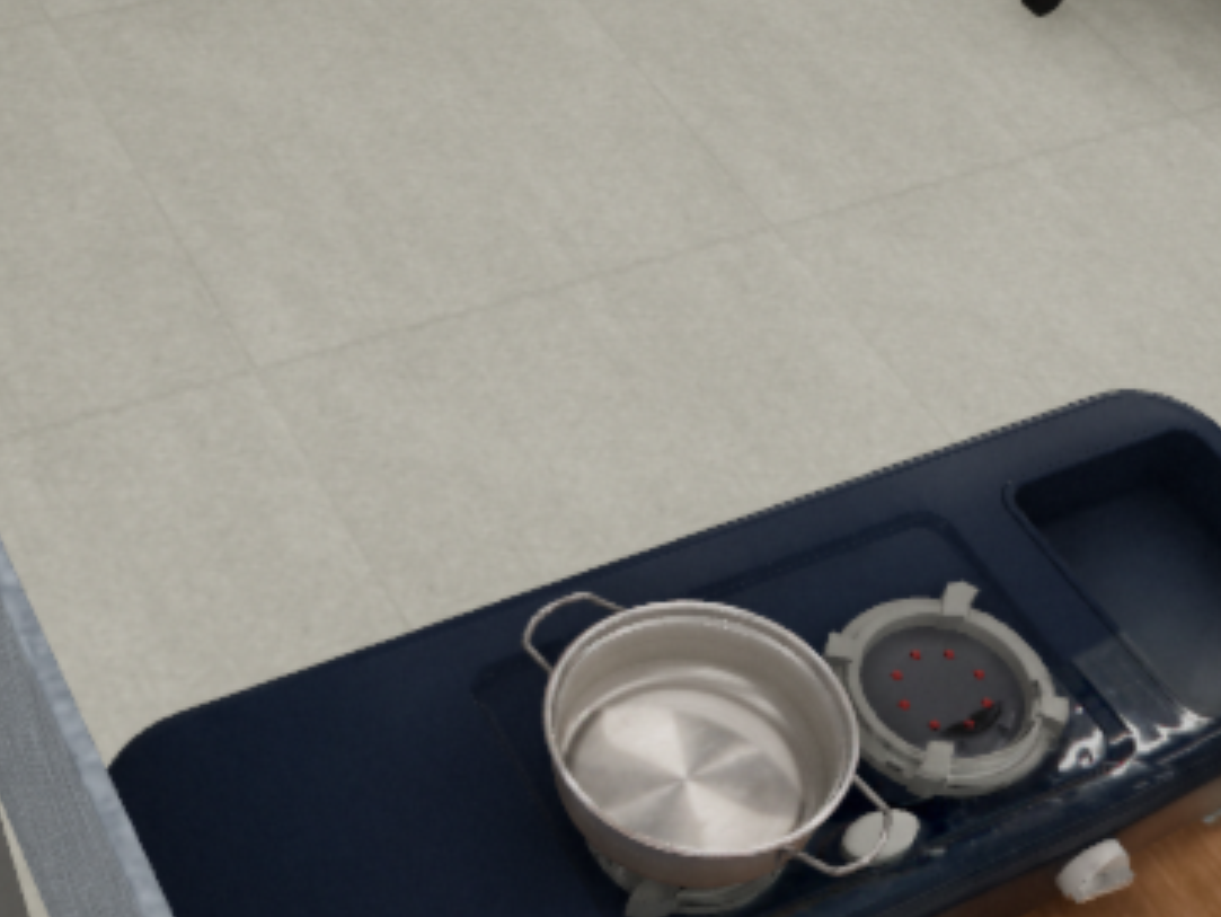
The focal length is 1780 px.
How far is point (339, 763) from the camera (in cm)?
58.2
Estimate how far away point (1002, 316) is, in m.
1.906
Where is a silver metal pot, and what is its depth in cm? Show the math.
Pixel: (749, 769)
Endpoints: (548, 749), (855, 721)
Size in the image = √((855 − 548)² + (749 − 721)²) = 308 px
Real size ≈ 10.0 cm
Depth = focal length × real size ÷ size in the image = 1780 × 10.0 ÷ 308 = 57.8 cm
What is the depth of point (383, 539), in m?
1.617
